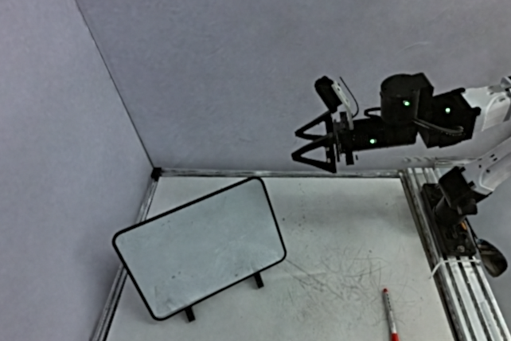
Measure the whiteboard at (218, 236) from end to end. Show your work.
True size ≈ 30.2 cm
Opposite edges: (131, 280), (273, 210)
Size in pixels = √((273 - 131)² + (280 - 210)²) = 158 px
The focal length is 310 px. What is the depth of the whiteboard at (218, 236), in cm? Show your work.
Distance from the camera = focal length × true size / size in pixels = 310 × 30.2 / 158 = 59.3 cm
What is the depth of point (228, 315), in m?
0.649
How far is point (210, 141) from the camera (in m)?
0.853
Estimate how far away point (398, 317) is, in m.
0.644
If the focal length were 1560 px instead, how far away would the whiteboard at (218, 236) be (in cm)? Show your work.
Distance from the camera = focal length × true size / size in pixels = 1560 × 30.2 / 158 = 298.2 cm
